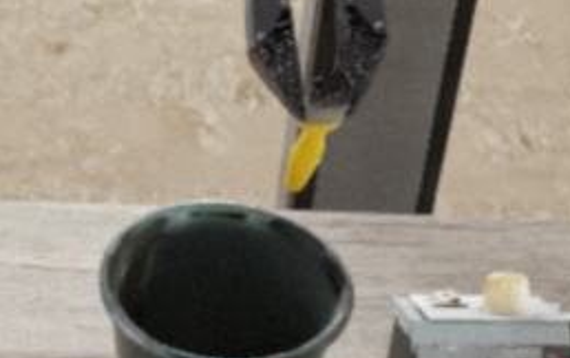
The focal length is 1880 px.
Question: Need depth of point (275, 109) from the camera.
1: 10.06 m
2: 18.31 m
3: 3.03 m
4: 5.52 m
Answer: 3

Question: Report the depth value at point (34, 332).
1: 1.48 m
2: 0.72 m
Answer: 1

Question: what is distance between the yellow handled brush located at (328, 111) and point (1, 69)
1: 1.94 m
2: 0.91 m
Answer: 1

Question: From where the camera is, is the yellow handled brush located at (328, 111) the more distant one compared to point (76, 82)?
1: No
2: Yes
Answer: 1

Question: Tell me the distance from the viewpoint to point (493, 160).
1: 6.37 m
2: 2.99 m
3: 1.41 m
Answer: 2

Question: Say how much deeper point (1, 69) sits than point (431, 341).
1: 3.12 m
2: 1.93 m
Answer: 2

Question: Estimate the distance from the camera to point (259, 85).
1: 3.08 m
2: 1.95 m
3: 1.23 m
Answer: 1

Question: What is the distance between point (275, 109) and point (259, 85), measured point to point?
1: 0.07 m
2: 0.10 m
Answer: 1

